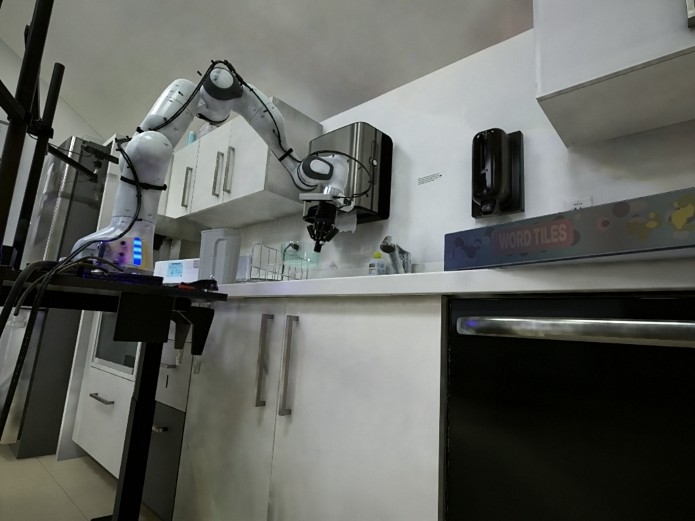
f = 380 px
Need the closer of the translucent bowl and the robot desk seen at (151, 317) to the camera.
Answer:
the robot desk
Need the closer of the flat box seen at (608, 220) and the cabinet door seen at (361, 370) to the camera.
Answer:
the flat box
With the gripper opened to 12 inches, will the translucent bowl fit between the fingers? Reply YES or NO.
Answer:
YES
how far away is the robot desk seen at (151, 317) from the faucet seen at (393, 256)
I need it in inches.
Answer:
28.6 inches
